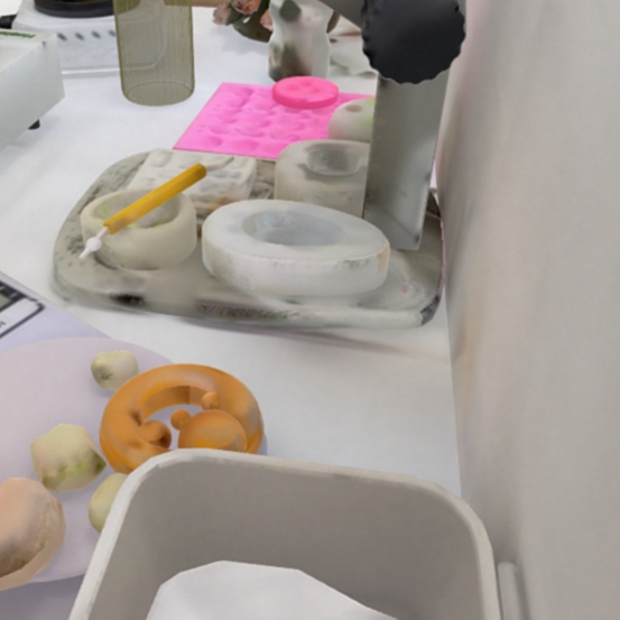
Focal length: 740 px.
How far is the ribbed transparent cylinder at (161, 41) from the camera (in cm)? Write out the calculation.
True size ~ 6.2 cm
Edge pixels: (116, 44), (192, 40)
Size in pixels = sqrt((192 - 116)**2 + (44 - 40)**2) = 76 px
Depth = focal length * true size / size in pixels = 740 * 6.2 / 76 = 60.4 cm
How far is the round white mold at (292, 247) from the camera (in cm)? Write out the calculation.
True size ~ 9.8 cm
Edge pixels: (201, 239), (388, 256)
Size in pixels = sqrt((388 - 201)**2 + (256 - 239)**2) = 188 px
Depth = focal length * true size / size in pixels = 740 * 9.8 / 188 = 38.6 cm
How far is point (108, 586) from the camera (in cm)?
21.6
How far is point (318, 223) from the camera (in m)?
0.41
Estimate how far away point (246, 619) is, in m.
0.22
